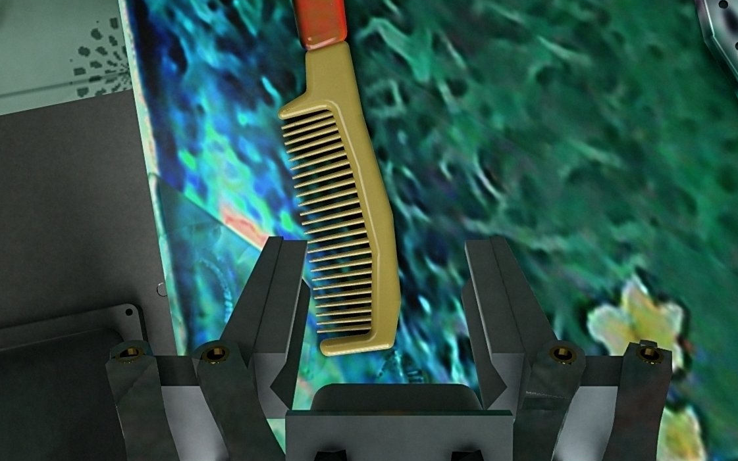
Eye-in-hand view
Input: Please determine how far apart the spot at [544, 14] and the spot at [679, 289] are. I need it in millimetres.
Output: Roughly 128 millimetres
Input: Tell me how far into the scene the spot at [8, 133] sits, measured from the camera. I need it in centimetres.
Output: Roughly 60.9 centimetres
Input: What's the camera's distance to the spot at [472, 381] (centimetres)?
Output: Roughly 26.8 centimetres
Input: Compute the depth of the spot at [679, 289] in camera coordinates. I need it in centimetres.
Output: Roughly 26.8 centimetres
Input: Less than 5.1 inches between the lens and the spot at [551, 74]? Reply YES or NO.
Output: NO
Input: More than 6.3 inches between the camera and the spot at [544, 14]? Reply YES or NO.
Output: YES
